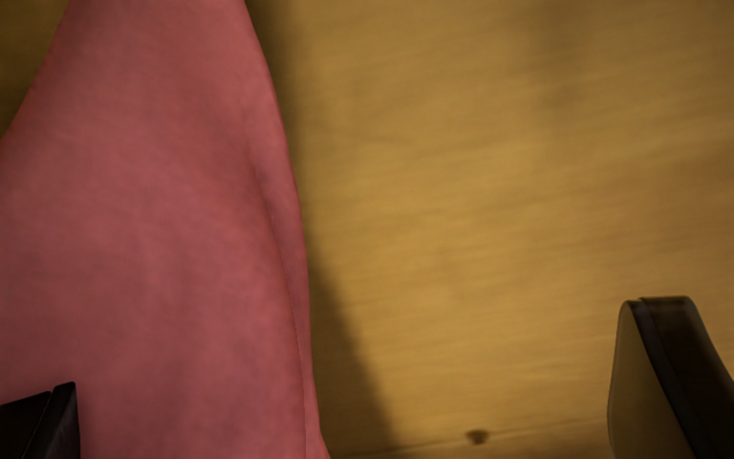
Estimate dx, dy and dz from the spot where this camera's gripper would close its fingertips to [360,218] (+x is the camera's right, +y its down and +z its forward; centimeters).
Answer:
(-0.1, -1.8, 4.3)

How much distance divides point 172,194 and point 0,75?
0.06 meters

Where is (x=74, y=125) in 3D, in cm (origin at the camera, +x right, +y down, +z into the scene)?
(-2.8, -1.0, 8.3)

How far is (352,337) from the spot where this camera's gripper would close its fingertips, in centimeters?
6.6

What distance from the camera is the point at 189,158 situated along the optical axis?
8.8 centimetres

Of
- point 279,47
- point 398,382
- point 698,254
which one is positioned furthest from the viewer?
point 398,382

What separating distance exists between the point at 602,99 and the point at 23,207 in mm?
85

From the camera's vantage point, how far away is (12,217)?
3.30 inches

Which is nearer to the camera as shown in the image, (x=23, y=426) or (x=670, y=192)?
(x=23, y=426)

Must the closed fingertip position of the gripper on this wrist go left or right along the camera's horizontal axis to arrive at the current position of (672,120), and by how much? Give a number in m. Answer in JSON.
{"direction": "right", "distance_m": 0.047}

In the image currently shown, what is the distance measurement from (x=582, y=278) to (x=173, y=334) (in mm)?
91

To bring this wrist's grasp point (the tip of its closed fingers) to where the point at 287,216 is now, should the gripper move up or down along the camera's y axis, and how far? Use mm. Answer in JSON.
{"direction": "up", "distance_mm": 18}

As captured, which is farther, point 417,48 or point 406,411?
point 406,411

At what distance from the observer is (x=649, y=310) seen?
0.292 ft

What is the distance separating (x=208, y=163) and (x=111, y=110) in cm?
1.2

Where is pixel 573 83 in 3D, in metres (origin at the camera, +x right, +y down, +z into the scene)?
(0.031, -0.022, 0.127)

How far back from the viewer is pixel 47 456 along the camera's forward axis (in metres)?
0.08

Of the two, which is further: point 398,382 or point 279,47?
point 398,382

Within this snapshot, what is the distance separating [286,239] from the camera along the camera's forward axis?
0.343 ft

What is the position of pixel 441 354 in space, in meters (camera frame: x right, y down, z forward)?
(0.015, 0.025, 0.174)

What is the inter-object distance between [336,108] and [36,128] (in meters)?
0.06

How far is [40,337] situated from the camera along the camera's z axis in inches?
3.36

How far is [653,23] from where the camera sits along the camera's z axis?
0.12 meters

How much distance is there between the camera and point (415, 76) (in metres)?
0.13

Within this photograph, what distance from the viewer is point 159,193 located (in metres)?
0.09

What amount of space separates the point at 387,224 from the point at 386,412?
0.190 feet

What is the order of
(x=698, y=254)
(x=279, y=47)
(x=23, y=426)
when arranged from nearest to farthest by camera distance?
(x=23, y=426), (x=279, y=47), (x=698, y=254)
